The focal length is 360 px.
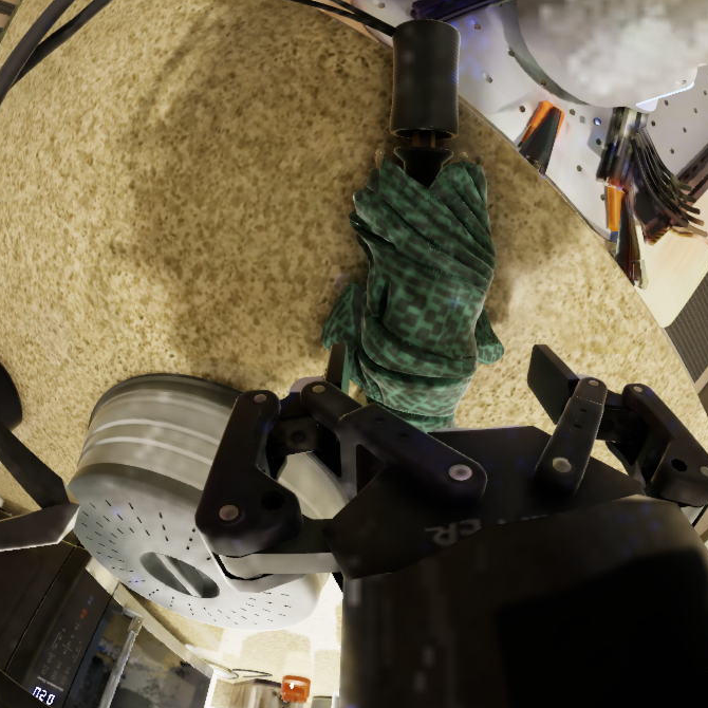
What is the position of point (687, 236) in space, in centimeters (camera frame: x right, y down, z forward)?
(35.7, -12.2, 25.2)

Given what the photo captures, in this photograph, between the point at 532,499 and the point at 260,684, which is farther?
the point at 260,684

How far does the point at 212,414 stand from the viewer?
0.713ft

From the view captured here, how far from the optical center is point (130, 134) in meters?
0.164

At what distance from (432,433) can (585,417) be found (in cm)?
4.5

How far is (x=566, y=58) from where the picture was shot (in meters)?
0.176

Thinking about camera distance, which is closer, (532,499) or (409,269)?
(532,499)

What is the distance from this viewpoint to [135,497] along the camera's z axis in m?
0.174

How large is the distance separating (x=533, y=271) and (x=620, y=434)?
117mm

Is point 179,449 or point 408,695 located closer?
point 408,695

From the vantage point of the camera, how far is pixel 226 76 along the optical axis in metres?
0.151

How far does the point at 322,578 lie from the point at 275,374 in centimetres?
15.5

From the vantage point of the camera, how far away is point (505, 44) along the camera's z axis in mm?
219

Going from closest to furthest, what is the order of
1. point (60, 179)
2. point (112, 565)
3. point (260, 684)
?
point (60, 179), point (112, 565), point (260, 684)

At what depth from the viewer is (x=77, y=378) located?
243 mm

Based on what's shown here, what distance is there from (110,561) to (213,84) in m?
0.363

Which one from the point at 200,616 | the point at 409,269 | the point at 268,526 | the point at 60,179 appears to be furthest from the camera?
the point at 200,616

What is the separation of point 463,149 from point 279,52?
0.117 meters

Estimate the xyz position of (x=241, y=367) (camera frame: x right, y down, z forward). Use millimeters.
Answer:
(-74, 9, 228)

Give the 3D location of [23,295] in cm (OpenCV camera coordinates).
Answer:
(-28.3, -4.5, 21.3)

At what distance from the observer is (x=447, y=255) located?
146 mm

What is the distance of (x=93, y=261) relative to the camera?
0.200m

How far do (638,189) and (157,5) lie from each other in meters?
0.424
